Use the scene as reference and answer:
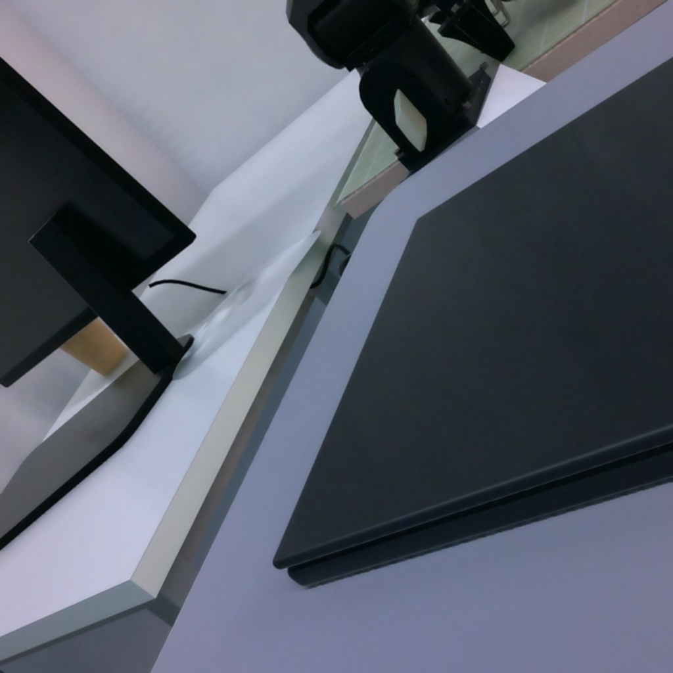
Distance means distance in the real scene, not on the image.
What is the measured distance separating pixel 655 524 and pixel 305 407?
0.27 m

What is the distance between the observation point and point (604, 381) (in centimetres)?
28.3

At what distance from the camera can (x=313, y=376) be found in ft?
1.72

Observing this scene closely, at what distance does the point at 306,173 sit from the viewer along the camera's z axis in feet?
4.24

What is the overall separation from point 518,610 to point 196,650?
0.18m

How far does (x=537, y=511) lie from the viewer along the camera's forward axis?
288 mm

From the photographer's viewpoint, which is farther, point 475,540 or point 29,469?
point 29,469

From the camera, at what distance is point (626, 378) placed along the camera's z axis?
0.28 m

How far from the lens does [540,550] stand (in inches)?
11.11

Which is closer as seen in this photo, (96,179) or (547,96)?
(547,96)

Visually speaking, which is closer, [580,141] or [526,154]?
[580,141]

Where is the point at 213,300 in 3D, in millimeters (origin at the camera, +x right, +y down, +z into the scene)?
(-155, -45, 1179)

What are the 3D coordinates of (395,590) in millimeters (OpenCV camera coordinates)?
(21, 88, 324)

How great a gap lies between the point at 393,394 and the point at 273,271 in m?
0.65

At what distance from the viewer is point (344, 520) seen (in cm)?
34.3

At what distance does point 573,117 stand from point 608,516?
0.29m

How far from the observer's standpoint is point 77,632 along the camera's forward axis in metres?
0.92

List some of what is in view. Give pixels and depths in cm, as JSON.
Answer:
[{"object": "monitor", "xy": [110, 236], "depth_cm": 101.6}]
